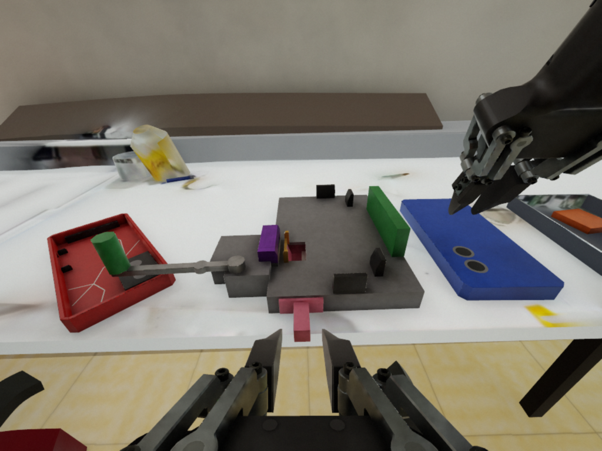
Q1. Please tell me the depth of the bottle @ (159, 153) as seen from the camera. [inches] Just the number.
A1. 18.1

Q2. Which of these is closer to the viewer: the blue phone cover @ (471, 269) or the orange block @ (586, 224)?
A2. blue phone cover

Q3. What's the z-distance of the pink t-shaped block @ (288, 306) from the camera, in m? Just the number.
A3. 0.204

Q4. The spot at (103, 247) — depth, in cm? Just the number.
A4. 19.5

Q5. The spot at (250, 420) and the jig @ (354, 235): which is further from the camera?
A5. jig @ (354, 235)

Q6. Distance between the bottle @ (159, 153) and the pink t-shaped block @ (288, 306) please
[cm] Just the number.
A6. 40.8

